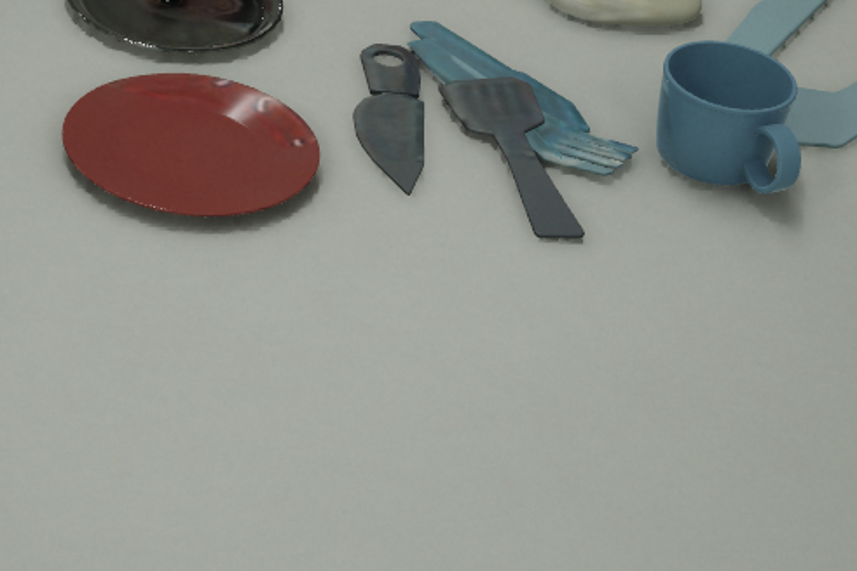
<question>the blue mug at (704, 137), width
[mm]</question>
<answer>53 mm</answer>
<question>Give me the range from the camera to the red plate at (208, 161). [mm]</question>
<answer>1153 mm</answer>
